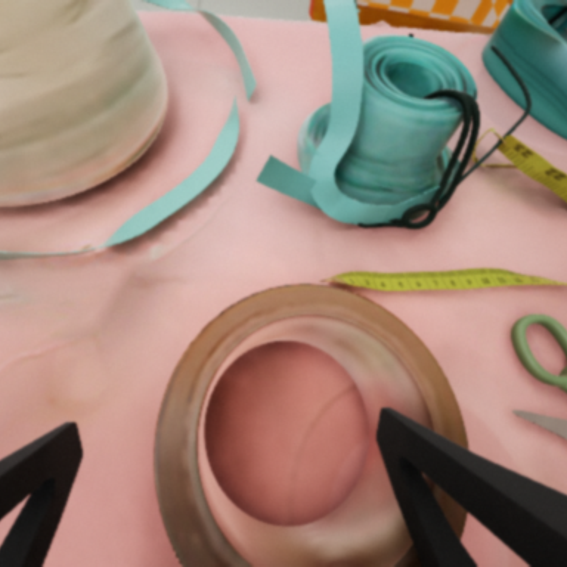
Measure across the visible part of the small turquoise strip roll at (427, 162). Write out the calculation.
Actual span ≈ 9.9 cm
Opposite edges: (413, 228), (451, 53)
Span in the image = √((451 - 413)² + (228 - 53)²) = 179 px
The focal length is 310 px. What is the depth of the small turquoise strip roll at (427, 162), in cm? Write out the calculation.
Distance = focal length · actual span / span in the image = 310 · 9.9 / 179 = 17.1 cm
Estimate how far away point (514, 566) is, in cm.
12.9
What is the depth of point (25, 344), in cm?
14.9
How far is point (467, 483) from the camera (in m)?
0.07
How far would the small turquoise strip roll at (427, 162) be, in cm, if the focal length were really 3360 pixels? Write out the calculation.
Distance = focal length · actual span / span in the image = 3360 · 9.9 / 179 = 185.8 cm
